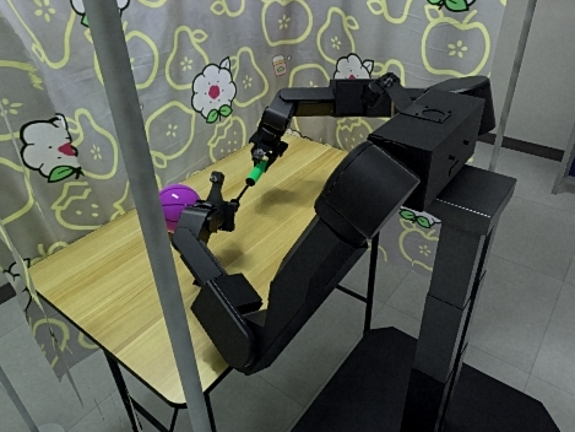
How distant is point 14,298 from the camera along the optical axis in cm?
212.0

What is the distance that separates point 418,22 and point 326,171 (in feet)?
1.727

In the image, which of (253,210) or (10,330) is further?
(10,330)

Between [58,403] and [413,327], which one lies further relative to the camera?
[413,327]

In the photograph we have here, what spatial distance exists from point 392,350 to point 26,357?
1.425 m

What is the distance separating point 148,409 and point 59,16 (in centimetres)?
129.6

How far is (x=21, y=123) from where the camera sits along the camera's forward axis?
1.049m

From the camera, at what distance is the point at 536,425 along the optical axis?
1.300 metres

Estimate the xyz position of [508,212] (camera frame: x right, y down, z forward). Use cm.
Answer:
(123.3, -1.9, 252.4)

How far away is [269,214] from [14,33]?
738 mm

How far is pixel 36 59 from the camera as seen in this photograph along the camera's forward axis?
0.982 m

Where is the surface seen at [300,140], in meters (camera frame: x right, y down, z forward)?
(0.051, -0.283, 1.692)

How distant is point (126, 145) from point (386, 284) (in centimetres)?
192.4

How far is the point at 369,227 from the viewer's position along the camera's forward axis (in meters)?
0.671

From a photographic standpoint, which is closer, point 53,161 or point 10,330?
point 53,161

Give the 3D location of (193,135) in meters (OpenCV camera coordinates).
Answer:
(-0.308, -0.264, 1.484)

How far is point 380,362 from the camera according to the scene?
1485 mm

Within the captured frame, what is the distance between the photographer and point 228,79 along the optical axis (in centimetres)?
152.3

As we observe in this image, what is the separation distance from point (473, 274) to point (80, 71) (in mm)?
1023

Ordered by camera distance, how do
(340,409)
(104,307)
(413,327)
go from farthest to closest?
(413,327) > (340,409) > (104,307)

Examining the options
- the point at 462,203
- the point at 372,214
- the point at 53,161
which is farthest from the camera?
the point at 53,161

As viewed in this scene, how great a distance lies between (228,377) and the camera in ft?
5.730

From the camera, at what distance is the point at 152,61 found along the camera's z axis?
1286mm
